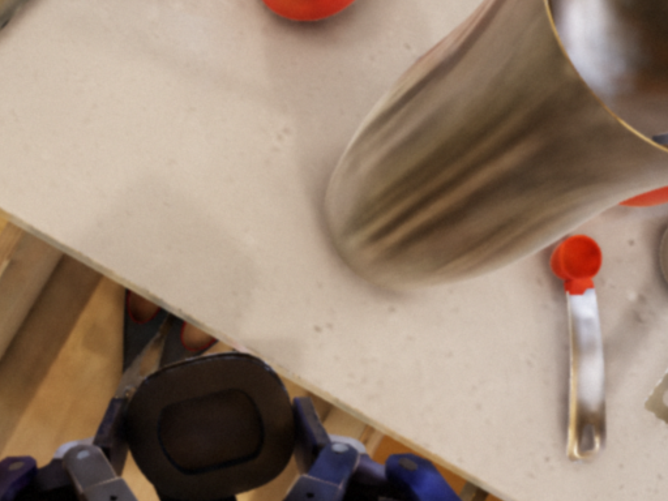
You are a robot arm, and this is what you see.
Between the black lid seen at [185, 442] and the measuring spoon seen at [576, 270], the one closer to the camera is the black lid.
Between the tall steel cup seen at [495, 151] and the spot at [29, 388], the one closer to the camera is the tall steel cup seen at [495, 151].
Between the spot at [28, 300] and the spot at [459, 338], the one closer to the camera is the spot at [459, 338].
